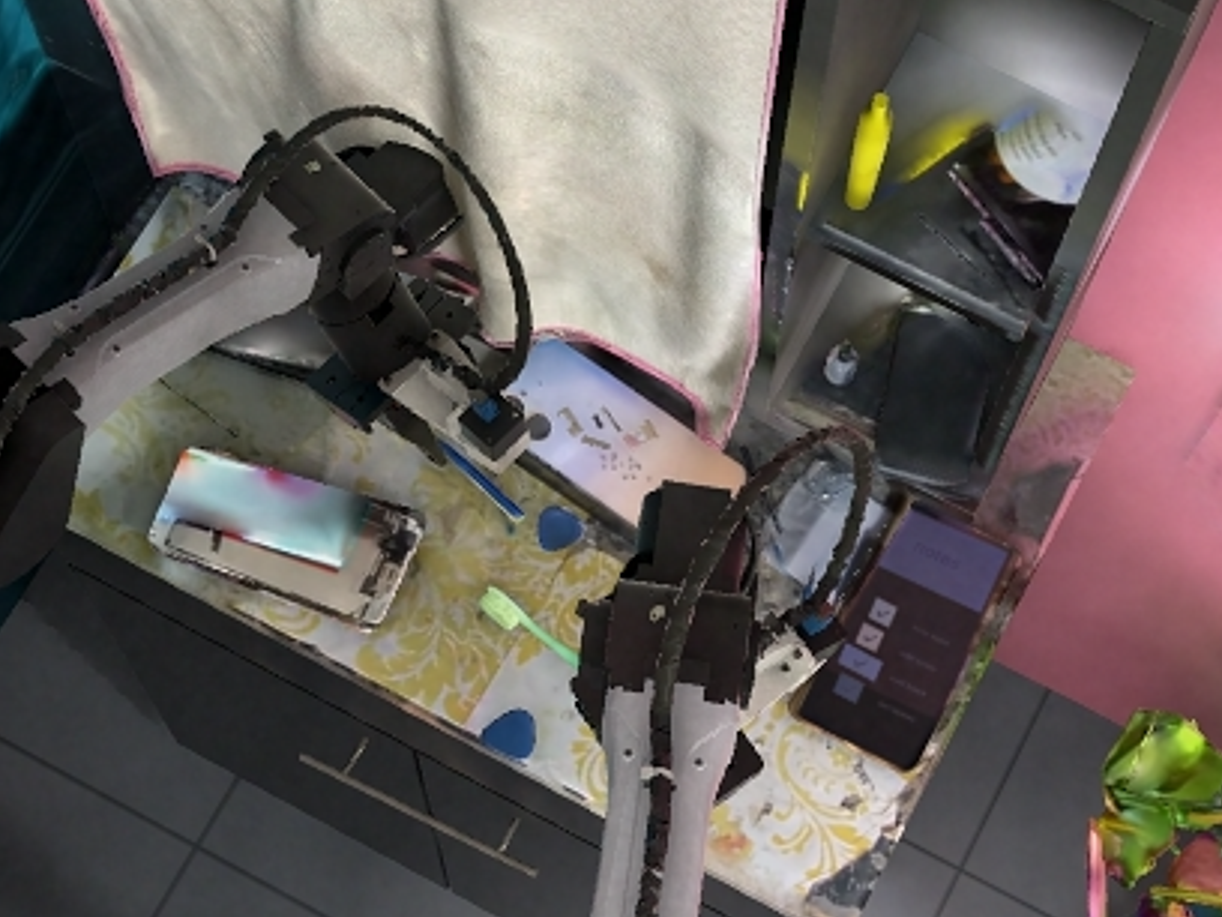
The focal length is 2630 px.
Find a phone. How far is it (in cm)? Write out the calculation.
Location: (894, 615)
Edge pixels: (846, 745), (963, 521)
Size in the image = √((963 − 846)² + (745 − 521)²) = 253 px
True size ≈ 16.6 cm
Distance from the camera = focal length × true size / size in the image = 2630 × 16.6 / 253 = 172.6 cm
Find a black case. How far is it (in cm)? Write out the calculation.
Location: (935, 367)
Edge pixels: (917, 482), (949, 322)
Size in the image = √((949 − 917)² + (482 − 322)²) = 163 px
True size ≈ 10.8 cm
Distance from the camera = focal length × true size / size in the image = 2630 × 10.8 / 163 = 174.3 cm
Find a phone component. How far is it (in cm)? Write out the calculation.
Location: (292, 528)
Edge pixels: (168, 487), (404, 570)
Size in the image = √((404 − 168)² + (570 − 487)²) = 250 px
True size ≈ 16.0 cm
Distance from the camera = focal length × true size / size in the image = 2630 × 16.0 / 250 = 168.3 cm
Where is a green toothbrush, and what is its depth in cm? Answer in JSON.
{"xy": [504, 603], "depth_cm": 165.4}
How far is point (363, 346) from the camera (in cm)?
157.6
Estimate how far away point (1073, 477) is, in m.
1.713
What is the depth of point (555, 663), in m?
1.656
